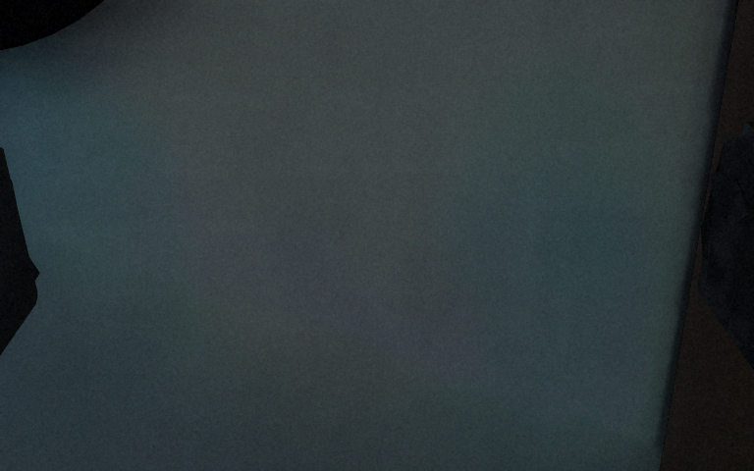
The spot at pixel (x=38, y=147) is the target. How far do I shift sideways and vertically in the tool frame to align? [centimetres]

To line the gripper up with the spot at pixel (x=38, y=147) in its own frame, it should move 5.3 centimetres to the left and 1.6 centimetres down.

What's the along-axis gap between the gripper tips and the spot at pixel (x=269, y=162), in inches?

Projected onto the approach axis, the distance from the fingertips to the spot at pixel (x=269, y=162) comes to 2.3 inches.

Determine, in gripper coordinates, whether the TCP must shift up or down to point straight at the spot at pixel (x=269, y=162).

For pointing at the spot at pixel (x=269, y=162), the required vertical shift in the gripper's frame is down.

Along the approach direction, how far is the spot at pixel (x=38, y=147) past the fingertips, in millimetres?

The gripper's remaining advance to be level with the spot at pixel (x=38, y=147) is 59 millimetres.

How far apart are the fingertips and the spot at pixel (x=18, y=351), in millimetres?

The straight-line distance between the gripper tips and the spot at pixel (x=18, y=351) is 103 millimetres.

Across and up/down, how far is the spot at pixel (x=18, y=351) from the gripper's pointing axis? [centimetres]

The alignment correction needed for the spot at pixel (x=18, y=351) in the gripper's frame is 6.4 centimetres to the left and 5.5 centimetres down.

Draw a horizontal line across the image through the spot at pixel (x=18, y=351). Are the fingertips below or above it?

The fingertips appear above the spot at pixel (x=18, y=351) in the image.

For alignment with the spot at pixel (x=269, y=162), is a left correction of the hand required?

Yes.

